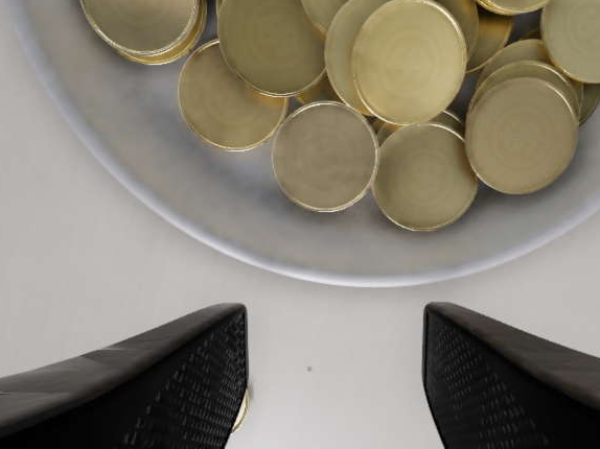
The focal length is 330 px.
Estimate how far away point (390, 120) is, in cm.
10.0
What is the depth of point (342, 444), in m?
0.12
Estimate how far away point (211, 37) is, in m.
0.10
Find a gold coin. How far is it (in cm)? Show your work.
Position in the image: (515, 120)
Edges: (521, 77), (521, 193)
Size in the image = 193 - 77 = 116 px
Real size ≈ 3.4 cm
Depth = focal length * real size / size in the image = 330 * 3.4 / 116 = 9.7 cm
